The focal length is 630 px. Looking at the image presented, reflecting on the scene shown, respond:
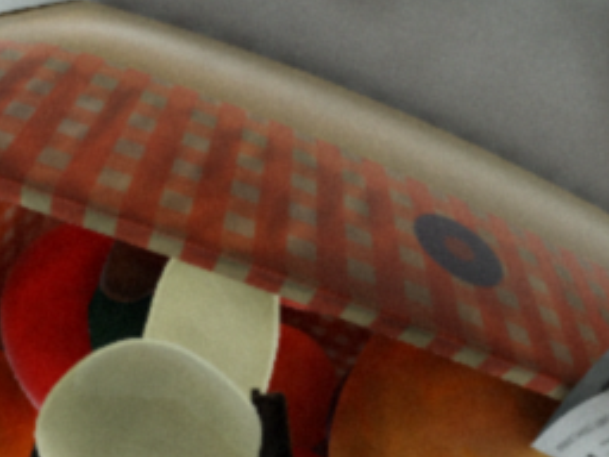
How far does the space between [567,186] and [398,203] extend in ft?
0.321

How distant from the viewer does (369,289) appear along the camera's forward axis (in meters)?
0.100

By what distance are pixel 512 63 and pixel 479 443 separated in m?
0.107

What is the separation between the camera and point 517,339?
0.107 meters

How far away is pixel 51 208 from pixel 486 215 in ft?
0.309

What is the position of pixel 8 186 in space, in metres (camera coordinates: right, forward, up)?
(-0.044, 0.088, 0.007)

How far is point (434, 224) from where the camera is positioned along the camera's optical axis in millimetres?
126

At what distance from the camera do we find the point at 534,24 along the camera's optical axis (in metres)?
0.162

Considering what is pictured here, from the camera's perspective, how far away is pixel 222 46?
17.6 cm

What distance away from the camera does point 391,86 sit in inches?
7.22

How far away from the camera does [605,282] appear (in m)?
0.143

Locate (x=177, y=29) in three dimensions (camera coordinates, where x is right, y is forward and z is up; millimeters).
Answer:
(-35, 175, 58)

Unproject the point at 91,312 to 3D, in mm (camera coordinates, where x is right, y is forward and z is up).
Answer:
(-60, 171, -23)

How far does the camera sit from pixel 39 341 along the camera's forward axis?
16.6 cm

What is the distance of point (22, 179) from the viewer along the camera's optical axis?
3.47 inches
